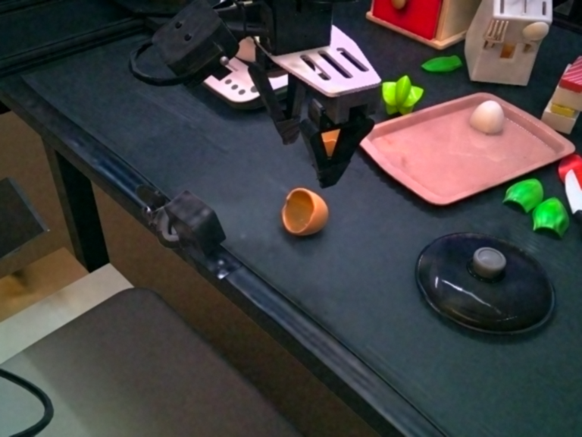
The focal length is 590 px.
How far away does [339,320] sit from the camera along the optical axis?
0.484 m

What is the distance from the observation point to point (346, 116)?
0.403 meters

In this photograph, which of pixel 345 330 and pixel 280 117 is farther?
pixel 280 117

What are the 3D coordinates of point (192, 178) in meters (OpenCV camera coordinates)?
(-0.103, -0.042, 0.618)

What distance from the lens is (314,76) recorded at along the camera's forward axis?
0.401 meters

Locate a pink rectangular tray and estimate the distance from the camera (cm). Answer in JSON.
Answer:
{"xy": [447, 171], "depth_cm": 64.0}

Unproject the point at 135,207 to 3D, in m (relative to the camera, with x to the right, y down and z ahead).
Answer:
(-0.156, -0.011, 0.591)

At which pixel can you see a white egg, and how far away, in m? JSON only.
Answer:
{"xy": [491, 117], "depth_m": 0.690}

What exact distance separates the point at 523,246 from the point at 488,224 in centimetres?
3.9

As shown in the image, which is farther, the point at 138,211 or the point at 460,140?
the point at 460,140

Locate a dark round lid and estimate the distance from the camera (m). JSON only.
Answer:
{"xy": [483, 279], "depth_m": 0.497}

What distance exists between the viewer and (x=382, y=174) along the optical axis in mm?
636

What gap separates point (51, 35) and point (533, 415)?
2.610 ft

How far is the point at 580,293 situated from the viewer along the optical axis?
0.517 m

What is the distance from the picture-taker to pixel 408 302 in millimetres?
501

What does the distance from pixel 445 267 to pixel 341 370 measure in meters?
0.136

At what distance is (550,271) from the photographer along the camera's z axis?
535mm

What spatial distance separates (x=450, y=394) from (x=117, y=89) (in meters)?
0.547

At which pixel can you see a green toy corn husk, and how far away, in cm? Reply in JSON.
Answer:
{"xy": [534, 193], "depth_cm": 60.5}

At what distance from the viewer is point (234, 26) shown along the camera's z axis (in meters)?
0.398

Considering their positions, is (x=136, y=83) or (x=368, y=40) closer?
(x=136, y=83)
